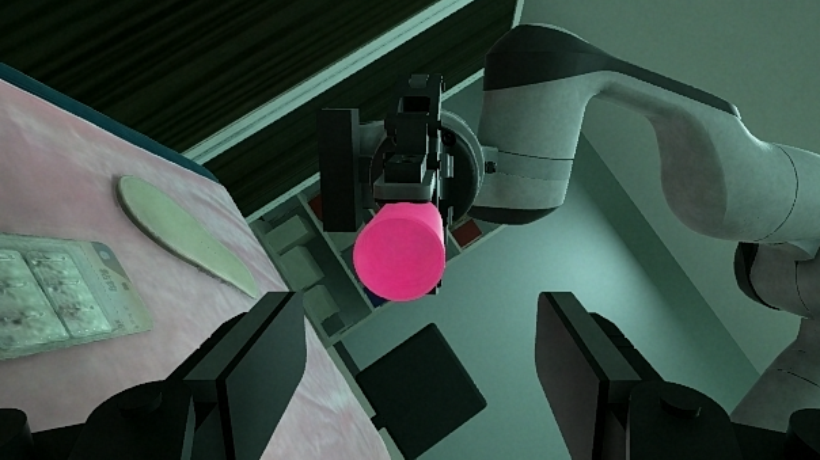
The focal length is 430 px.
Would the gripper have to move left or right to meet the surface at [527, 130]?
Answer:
My answer: right.
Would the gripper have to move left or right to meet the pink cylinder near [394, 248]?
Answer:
My answer: left.
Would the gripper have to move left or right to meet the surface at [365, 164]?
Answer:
My answer: left.
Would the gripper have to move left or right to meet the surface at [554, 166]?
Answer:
My answer: right.
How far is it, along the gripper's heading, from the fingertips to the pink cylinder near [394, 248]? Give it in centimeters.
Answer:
8 centimeters more.
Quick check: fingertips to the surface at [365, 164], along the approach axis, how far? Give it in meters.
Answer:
The surface at [365, 164] is 0.23 meters ahead.
